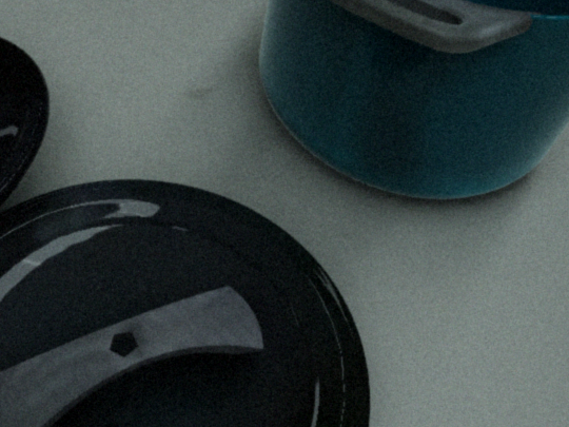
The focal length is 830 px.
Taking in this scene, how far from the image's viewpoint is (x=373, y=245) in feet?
0.867

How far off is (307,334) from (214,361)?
23 millimetres

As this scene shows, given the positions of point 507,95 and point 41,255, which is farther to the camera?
point 507,95

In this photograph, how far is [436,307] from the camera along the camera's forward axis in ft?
0.834

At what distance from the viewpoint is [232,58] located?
0.997 feet

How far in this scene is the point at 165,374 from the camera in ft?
0.643

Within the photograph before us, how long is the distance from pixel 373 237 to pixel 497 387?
59 mm

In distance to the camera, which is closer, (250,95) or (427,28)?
(427,28)

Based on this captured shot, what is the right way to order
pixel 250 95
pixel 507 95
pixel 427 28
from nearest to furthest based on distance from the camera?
pixel 427 28, pixel 507 95, pixel 250 95

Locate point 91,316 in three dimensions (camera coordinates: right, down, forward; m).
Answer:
(-0.048, 0.025, 0.201)

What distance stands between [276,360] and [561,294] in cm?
11.0

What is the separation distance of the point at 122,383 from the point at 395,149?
0.364ft

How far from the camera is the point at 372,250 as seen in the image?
0.263m

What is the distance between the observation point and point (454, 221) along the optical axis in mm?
275

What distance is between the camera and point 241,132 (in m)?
0.283

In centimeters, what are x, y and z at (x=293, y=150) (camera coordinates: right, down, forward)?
(0.3, -2.2, 28.2)

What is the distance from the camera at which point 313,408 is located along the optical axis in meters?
0.192
